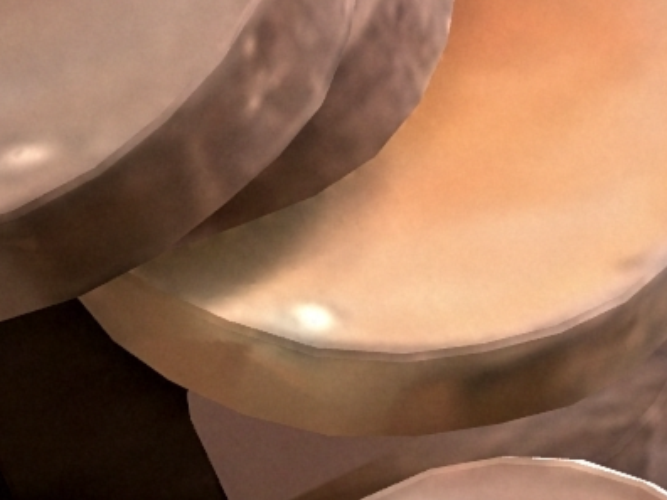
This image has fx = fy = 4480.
Prompt: Distance from point (536, 399) to point (583, 337)? I need it in mm. Leave out the unit.
Response: 10

Prompt: depth of point (536, 399)
I need it in mm. Leave out the unit.
Response: 509

Prompt: Could you work out the distance between point (181, 308) and point (511, 302)? I need it in mm. Leave out the unit.
Response: 37

Prompt: Taking depth into account, what's the distance between point (165, 66) and point (368, 53)? I need it in mm. Leave out the unit.
Response: 35

Prompt: How far into the scene is point (181, 308), counting from the camera? I need it in mm. Leave out the unit.
Response: 506

Prompt: the camera and point (511, 302) less than 270 mm apart? Reply YES or NO.
Response: NO

Prompt: What is the distance between the camera and point (583, 337)? I need it in mm. Leave out the unit.
Response: 505

